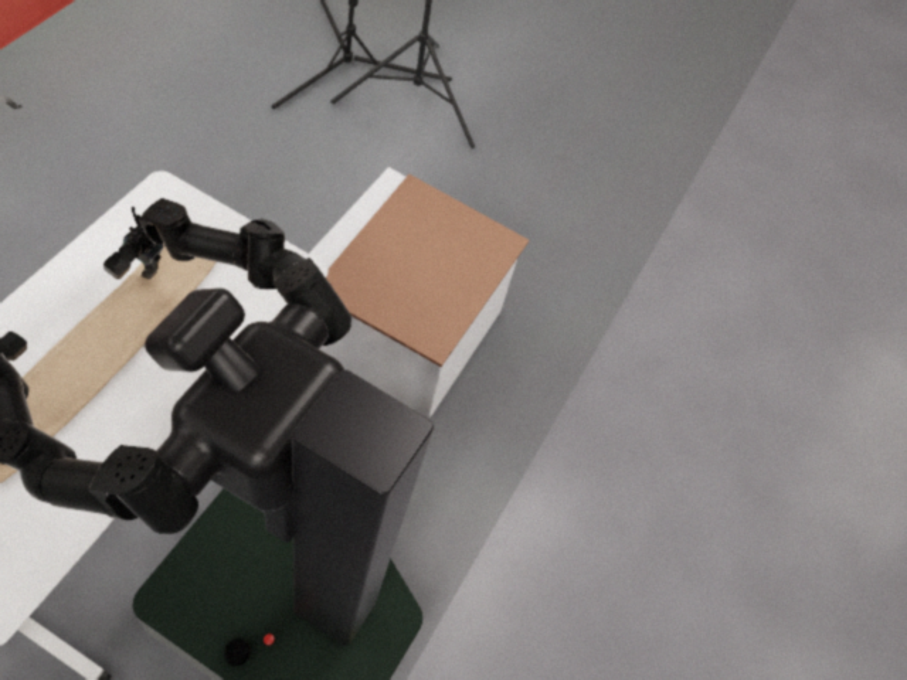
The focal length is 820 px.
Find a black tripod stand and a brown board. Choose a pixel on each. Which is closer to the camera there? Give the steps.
Black tripod stand: at (332, 67), depth ≈ 376.7 cm
Brown board: at (445, 268), depth ≈ 274.6 cm
Comparison: 274.6 < 376.7
Closer: brown board
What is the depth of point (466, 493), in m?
2.819
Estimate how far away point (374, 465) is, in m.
1.253
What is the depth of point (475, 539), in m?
2.739
